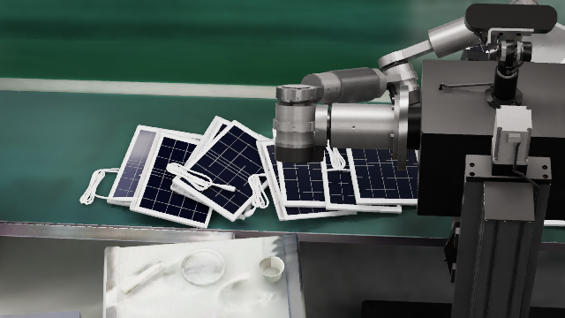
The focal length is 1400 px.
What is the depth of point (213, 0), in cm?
337.2
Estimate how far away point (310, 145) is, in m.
2.536
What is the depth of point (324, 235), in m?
2.896
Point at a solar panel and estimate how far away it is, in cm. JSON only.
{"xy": [173, 206], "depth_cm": 292.3}
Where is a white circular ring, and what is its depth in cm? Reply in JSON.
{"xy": [209, 265], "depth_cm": 263.9}
